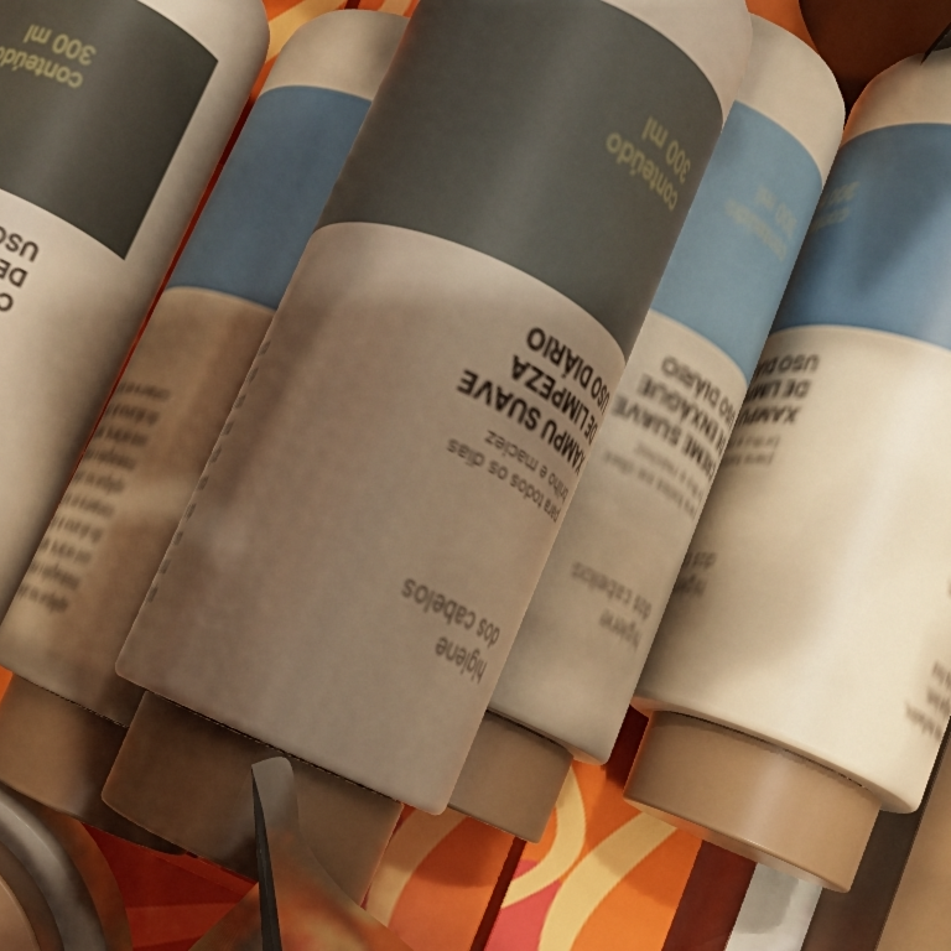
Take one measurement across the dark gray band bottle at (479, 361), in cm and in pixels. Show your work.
Actual span: about 5.5 cm
Opposite edges: (290, 281), (605, 414)
Span in pixels = sqrt((605 - 290)^2 + (414 - 281)^2) = 342 px
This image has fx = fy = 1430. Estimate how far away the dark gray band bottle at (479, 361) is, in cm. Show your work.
Distance = focal length * actual span / span in pixels = 1430 * 5.5 / 342 = 23.0 cm
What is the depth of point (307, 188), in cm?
27.1
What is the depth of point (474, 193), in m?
0.219
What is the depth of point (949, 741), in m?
0.276
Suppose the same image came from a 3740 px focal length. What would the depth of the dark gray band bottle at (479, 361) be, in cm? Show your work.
Distance = focal length * actual span / span in pixels = 3740 * 5.5 / 342 = 60.1 cm
